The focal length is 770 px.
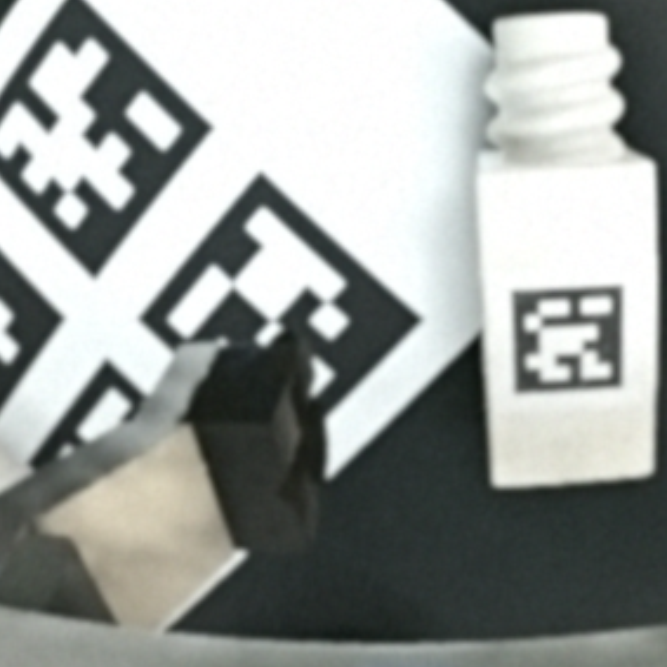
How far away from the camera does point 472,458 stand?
17.2cm

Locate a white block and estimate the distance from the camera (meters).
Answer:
(533, 307), 0.127 meters

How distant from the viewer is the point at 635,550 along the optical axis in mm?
174

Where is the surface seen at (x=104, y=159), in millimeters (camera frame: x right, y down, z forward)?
(-52, -37, 164)

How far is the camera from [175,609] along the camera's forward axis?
75mm

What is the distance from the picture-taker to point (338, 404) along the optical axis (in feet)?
0.568

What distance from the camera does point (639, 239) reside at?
12.0 cm

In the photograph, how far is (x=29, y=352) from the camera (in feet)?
0.607

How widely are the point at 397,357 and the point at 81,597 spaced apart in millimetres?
116

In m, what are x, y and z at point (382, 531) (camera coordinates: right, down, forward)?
(0.011, 0.048, 0.183)

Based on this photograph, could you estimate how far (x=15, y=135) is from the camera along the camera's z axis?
167 mm

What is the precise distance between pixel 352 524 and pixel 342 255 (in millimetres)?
67

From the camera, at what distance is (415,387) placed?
168 millimetres
